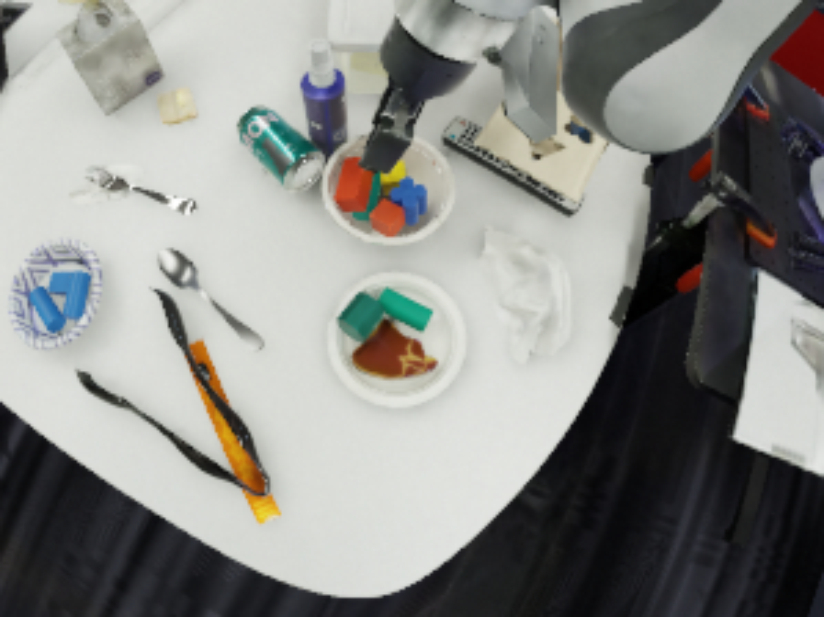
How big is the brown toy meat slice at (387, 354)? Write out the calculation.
Actual span ≈ 6.3 cm
Edges: (369, 338), (412, 377)
Span in the image = √((412 - 369)² + (377 - 338)²) = 58 px
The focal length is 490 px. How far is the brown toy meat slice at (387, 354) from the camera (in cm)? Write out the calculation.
Depth = focal length · actual span / span in the image = 490 · 6.3 / 58 = 53.2 cm
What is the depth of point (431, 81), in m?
0.345
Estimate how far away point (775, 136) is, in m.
0.477
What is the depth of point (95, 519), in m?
1.116
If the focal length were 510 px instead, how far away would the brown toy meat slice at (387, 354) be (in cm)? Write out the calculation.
Depth = focal length · actual span / span in the image = 510 · 6.3 / 58 = 55.4 cm
